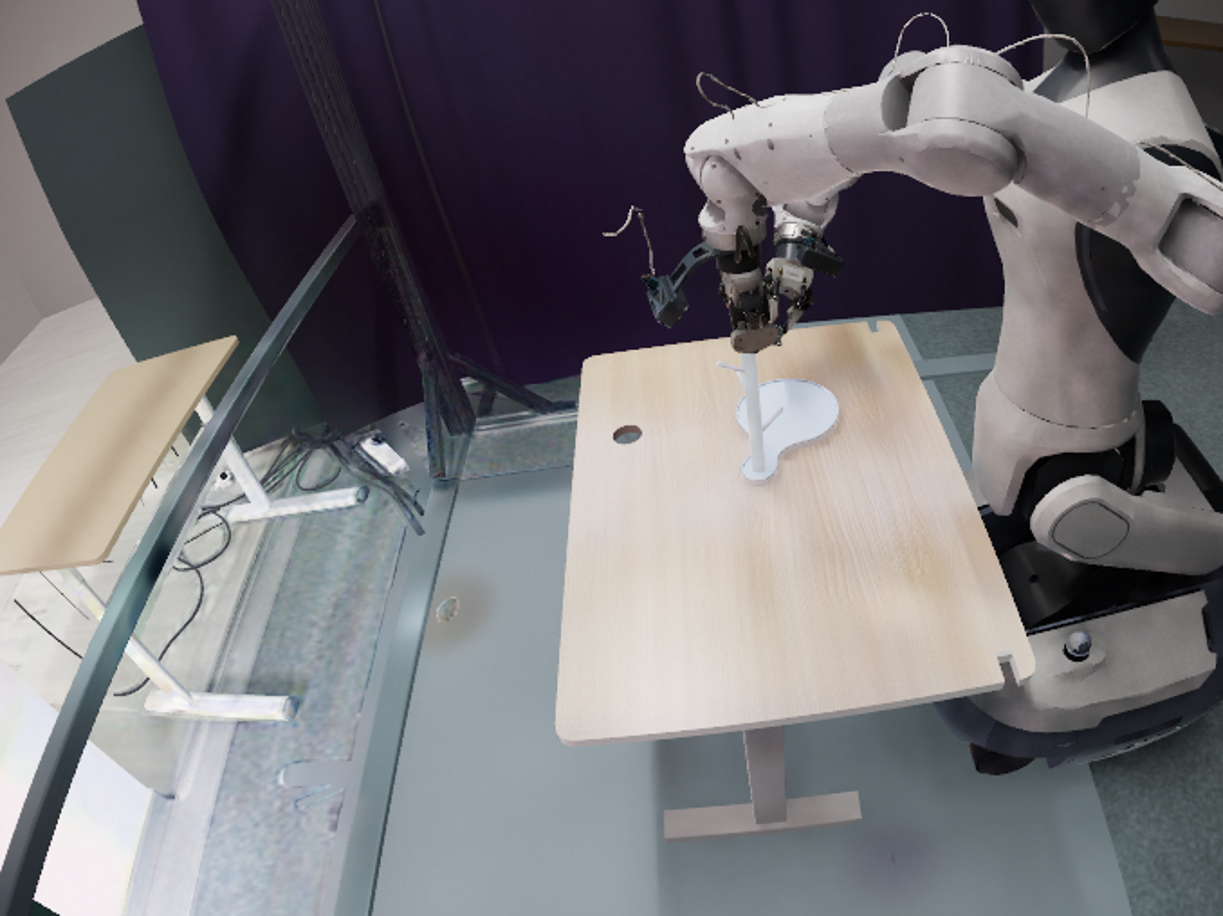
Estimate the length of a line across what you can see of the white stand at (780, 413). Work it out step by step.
True size ≈ 17.0 cm
Endpoints: (738, 423), (836, 401)
Size in the image = √((836 - 738)² + (423 - 401)²) = 100 px
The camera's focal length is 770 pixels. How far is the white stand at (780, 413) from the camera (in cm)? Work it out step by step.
Depth = focal length × true size / size in the image = 770 × 17.0 / 100 = 130.9 cm
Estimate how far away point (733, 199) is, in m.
0.803
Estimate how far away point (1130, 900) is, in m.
1.092
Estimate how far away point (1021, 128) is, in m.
0.530
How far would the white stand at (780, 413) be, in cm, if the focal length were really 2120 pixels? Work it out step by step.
Depth = focal length × true size / size in the image = 2120 × 17.0 / 100 = 360.4 cm
